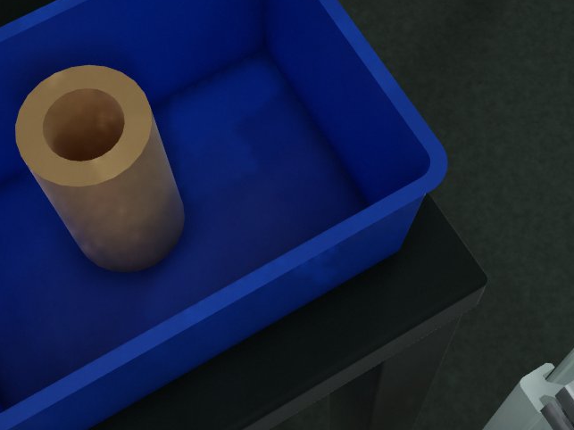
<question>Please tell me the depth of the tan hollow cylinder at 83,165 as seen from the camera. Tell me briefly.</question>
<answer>I'd say 0.292 m.</answer>
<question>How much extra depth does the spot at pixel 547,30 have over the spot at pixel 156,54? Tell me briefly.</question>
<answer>Roughly 0.888 m.</answer>
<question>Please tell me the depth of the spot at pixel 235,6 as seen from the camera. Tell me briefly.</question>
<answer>The depth is 0.362 m.</answer>
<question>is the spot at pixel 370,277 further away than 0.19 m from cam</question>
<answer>yes</answer>
